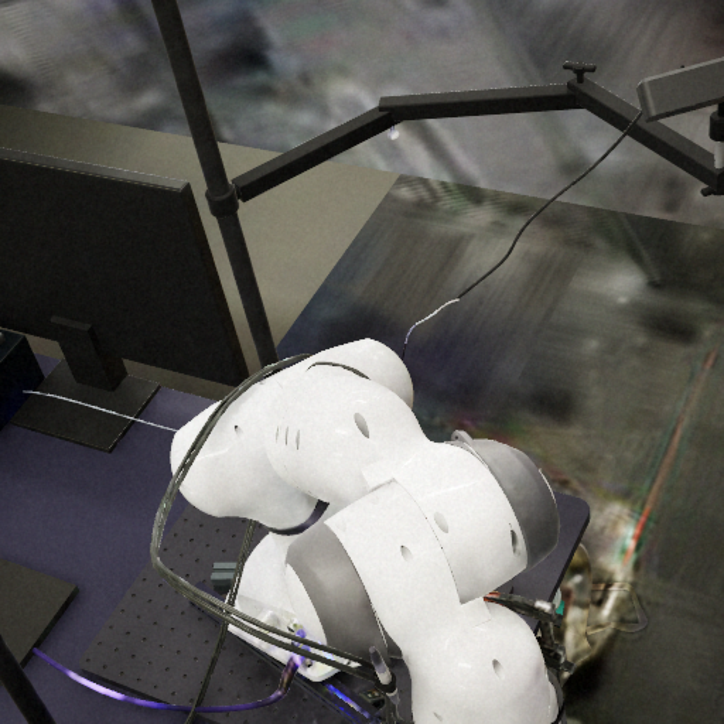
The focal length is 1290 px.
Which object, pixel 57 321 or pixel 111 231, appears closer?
pixel 111 231

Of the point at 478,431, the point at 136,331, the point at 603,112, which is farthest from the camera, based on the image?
the point at 478,431

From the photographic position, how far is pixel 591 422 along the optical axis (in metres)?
2.74

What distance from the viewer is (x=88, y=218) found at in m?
1.66

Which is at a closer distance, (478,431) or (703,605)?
(703,605)

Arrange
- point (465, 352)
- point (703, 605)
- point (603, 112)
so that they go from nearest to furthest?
1. point (603, 112)
2. point (703, 605)
3. point (465, 352)

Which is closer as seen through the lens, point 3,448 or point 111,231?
point 111,231

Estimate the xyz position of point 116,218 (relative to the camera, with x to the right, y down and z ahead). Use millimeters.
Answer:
(-311, -182, 1637)

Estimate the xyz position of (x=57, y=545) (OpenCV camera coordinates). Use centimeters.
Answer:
(-41.0, 24.6, 173.9)

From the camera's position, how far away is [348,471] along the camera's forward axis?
1.00 metres

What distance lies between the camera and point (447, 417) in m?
2.81

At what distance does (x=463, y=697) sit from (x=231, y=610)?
185 mm

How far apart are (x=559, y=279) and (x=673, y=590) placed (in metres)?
0.91

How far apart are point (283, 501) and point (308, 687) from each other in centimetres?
32.2

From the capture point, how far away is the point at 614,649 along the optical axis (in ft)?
7.68

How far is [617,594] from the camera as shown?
2423mm

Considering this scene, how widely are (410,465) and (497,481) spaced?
7.1 centimetres

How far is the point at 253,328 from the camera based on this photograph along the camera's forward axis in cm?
160.4

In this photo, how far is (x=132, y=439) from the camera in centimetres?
185.9

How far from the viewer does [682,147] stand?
4.456ft

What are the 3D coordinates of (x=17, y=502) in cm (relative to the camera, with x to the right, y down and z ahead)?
(-48.1, 19.7, 180.6)

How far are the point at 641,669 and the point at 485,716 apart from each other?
1440 millimetres

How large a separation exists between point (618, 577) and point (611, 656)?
174mm
